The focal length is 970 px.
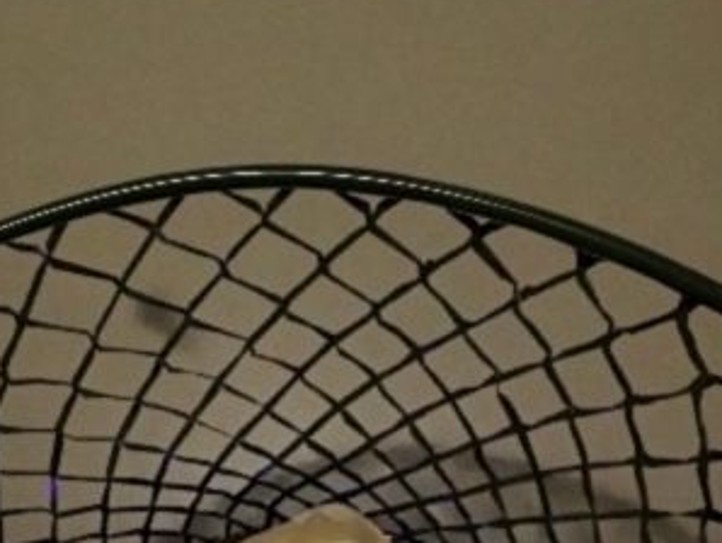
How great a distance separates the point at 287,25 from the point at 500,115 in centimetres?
6.6

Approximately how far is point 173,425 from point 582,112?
12.7 centimetres

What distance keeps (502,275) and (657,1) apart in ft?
0.552

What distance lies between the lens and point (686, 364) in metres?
0.218

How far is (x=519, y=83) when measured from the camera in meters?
0.254

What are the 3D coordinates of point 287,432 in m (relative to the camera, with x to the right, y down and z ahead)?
(-0.017, 0.036, 0.218)

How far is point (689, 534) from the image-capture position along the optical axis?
7.94 inches

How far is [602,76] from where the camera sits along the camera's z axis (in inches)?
9.97

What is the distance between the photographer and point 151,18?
27.5 cm

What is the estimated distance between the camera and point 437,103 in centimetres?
25.4

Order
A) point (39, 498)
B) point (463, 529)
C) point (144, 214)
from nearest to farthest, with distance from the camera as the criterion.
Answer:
point (463, 529), point (39, 498), point (144, 214)

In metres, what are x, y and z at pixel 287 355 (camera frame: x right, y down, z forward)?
(-0.017, 0.020, 0.226)

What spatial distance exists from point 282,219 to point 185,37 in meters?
0.067

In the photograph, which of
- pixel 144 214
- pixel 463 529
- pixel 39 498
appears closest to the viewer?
pixel 463 529

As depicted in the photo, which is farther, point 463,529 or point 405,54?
point 405,54

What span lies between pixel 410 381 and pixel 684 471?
0.198 ft

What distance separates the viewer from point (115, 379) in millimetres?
227

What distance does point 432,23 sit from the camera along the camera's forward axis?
26.6cm

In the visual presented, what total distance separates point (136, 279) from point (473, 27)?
11.2cm

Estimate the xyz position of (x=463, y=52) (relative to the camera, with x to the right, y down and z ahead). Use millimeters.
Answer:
(27, -58, 260)

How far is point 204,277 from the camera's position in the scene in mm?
237
